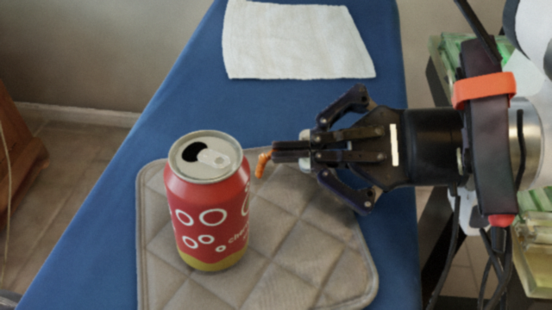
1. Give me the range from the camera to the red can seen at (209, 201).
28.2 cm, roughly.
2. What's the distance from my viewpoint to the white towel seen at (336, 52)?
It's roughly 64.4 cm from the lens.
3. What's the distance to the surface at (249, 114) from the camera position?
I'd estimate 52.9 cm.
